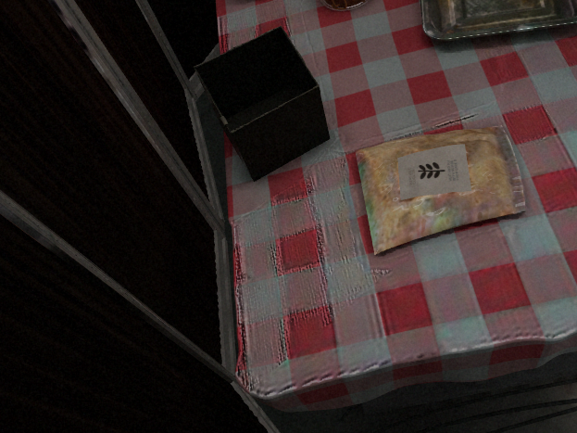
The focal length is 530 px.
<question>What's the depth of the surface at (485, 235) in this frame (cm)?</question>
<answer>48.4</answer>
<question>camera to the surface at (505, 398) distance pls
[cm]</question>
<answer>102.1</answer>
<question>Work out how far the black open box at (259, 120) is from the camera's viewpoint. [cm]</question>
<answer>51.0</answer>
<question>Based on this photo, what's the distance between the surface at (106, 30) and the surface at (299, 400) (cm)?</question>
<answer>78.7</answer>
<question>Tell me the distance from the camera to the surface at (143, 133). [cm]</question>
<answer>99.0</answer>
<question>Distance of the black open box at (259, 120) relative to the surface at (332, 96) (cm)?</question>
<answer>13.8</answer>
<question>Report the point-to-point distance between the surface at (485, 235) and the surface at (463, 365). [cm]</question>
<answer>11.9</answer>
<question>If I drew a straight line from the surface at (143, 133) to the surface at (505, 398), how long would it be (cm)?</question>
<answer>85.4</answer>
